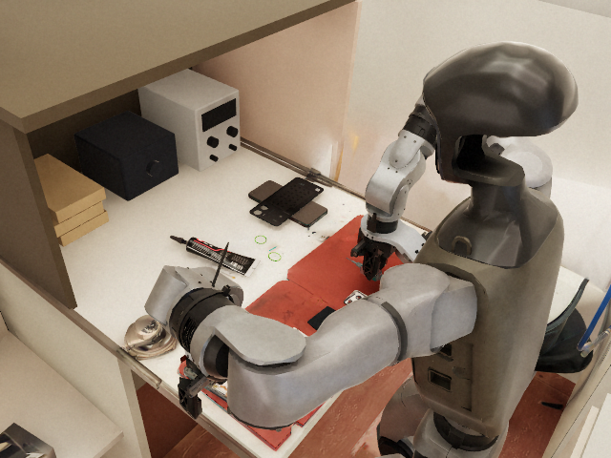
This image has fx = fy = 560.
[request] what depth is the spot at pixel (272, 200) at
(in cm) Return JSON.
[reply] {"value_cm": 114}
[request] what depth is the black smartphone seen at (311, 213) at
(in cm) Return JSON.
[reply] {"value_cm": 111}
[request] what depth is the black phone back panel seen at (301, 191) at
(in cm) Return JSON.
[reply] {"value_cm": 117}
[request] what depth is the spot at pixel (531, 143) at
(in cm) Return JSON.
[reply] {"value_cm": 73}
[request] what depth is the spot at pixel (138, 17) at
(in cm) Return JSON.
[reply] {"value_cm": 81}
